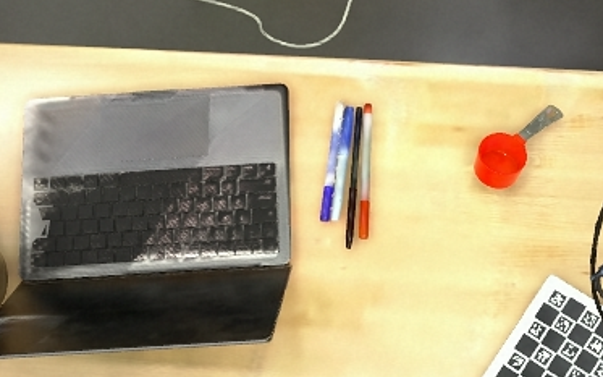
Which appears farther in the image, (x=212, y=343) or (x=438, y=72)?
(x=438, y=72)

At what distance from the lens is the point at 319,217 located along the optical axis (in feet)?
5.214

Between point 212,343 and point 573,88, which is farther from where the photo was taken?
point 573,88

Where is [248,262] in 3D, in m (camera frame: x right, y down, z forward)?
(-0.058, 0.081, 1.570)

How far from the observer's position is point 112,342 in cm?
140.0

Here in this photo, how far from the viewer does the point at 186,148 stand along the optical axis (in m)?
1.619

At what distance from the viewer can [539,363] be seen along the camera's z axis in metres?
1.503

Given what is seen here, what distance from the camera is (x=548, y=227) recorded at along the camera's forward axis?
155.2 cm

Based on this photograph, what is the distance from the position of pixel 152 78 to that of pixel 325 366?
395 mm

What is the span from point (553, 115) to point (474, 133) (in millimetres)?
90

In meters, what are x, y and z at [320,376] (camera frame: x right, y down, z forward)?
(0.021, 0.199, 1.536)

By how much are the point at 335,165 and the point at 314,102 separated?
83 mm

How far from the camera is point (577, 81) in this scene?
5.240 feet

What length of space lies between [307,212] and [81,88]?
12.22 inches

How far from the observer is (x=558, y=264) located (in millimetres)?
1538

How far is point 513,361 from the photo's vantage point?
1.507 meters
